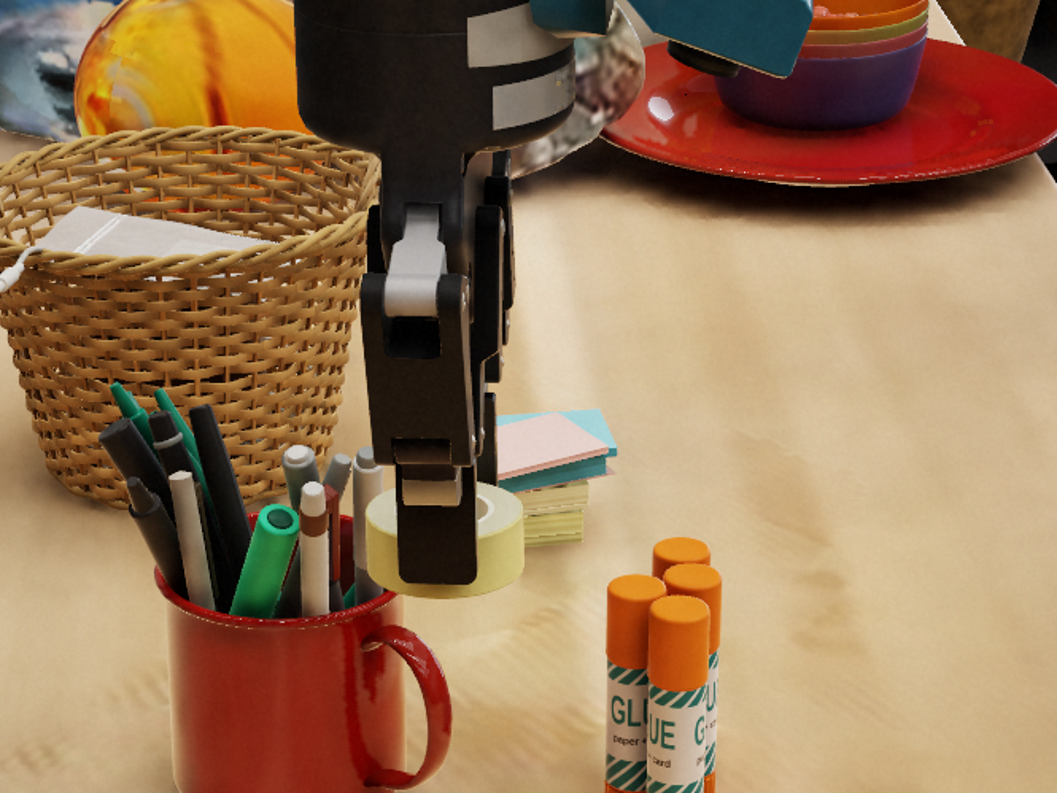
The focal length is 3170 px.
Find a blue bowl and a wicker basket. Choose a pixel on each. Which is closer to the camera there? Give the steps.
Blue bowl: at (867, 77), depth ≈ 166.6 cm
Wicker basket: at (318, 404), depth ≈ 128.1 cm
Compare the depths: 128.1 < 166.6
Closer to the camera: wicker basket
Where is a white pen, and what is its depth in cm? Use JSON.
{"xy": [194, 523], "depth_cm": 101.7}
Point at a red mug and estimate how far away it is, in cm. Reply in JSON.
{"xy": [304, 682], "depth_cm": 102.2}
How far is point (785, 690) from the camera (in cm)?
113.7
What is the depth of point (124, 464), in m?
1.04
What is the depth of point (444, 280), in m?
0.81
